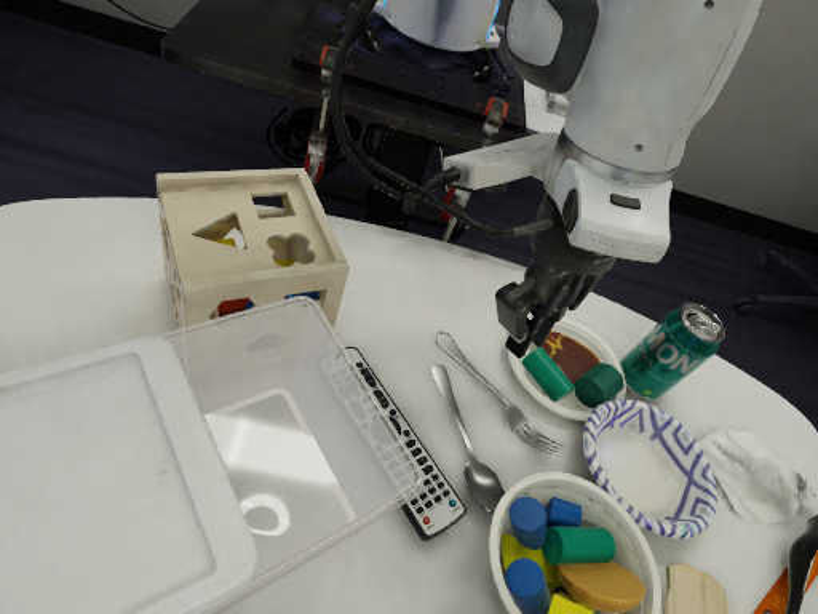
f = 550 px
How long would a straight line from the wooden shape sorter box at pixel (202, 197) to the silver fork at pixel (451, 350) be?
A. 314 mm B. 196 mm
A. 314 mm
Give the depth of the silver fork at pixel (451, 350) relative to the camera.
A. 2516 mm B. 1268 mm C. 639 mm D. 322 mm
C. 639 mm
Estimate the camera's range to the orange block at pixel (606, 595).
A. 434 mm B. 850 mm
A. 434 mm
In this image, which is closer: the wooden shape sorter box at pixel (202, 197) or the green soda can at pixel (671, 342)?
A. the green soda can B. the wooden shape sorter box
B. the wooden shape sorter box
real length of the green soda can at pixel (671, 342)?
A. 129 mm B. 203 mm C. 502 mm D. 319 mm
A. 129 mm
